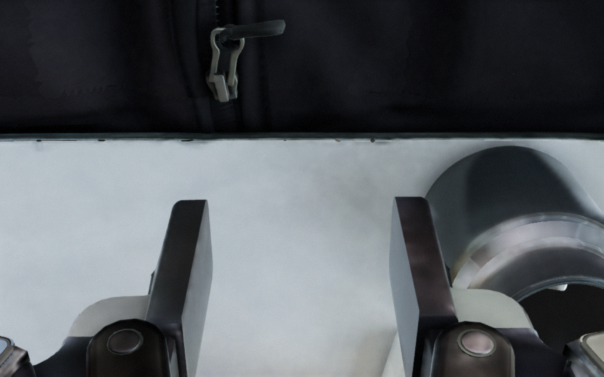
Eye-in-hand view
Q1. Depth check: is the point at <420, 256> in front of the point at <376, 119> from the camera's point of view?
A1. Yes.

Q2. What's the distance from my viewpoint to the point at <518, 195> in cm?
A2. 20.6 cm.

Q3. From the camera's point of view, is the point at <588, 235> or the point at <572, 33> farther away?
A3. The point at <572, 33>.

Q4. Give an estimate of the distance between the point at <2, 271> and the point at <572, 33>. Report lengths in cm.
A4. 21.2 cm.

